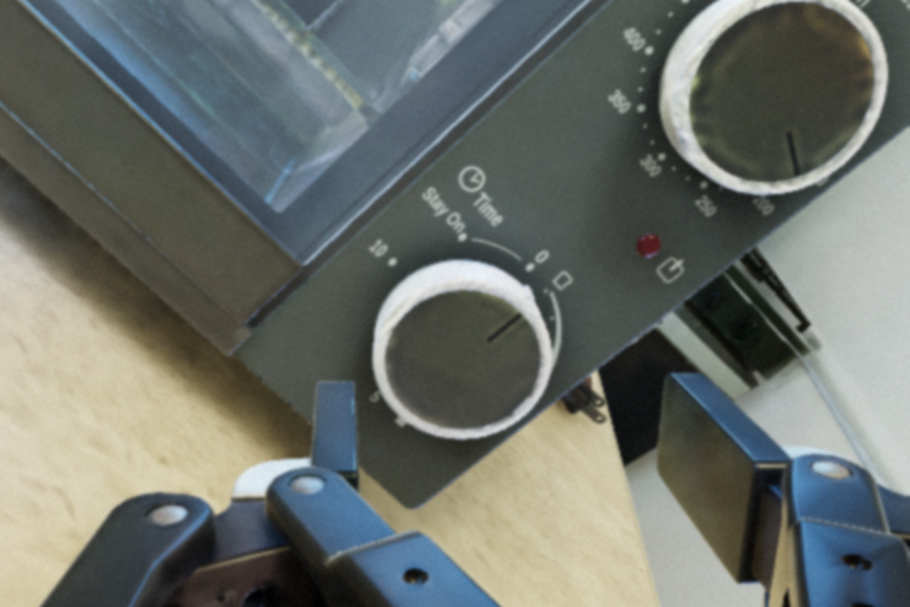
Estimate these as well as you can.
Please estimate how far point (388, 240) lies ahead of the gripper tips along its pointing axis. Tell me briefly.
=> Along the tool axis, point (388, 240) sits beyond the tool tip by 5.0 cm.
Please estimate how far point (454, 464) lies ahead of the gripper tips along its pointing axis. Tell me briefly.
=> Along the tool axis, point (454, 464) sits beyond the tool tip by 5.3 cm.
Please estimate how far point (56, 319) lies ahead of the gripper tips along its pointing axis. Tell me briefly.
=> Along the tool axis, point (56, 319) sits beyond the tool tip by 5.2 cm.
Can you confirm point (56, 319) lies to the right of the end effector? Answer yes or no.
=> No
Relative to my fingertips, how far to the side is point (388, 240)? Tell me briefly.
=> Relative to the jaws, the side-to-side position of point (388, 240) is 2.0 cm to the left.
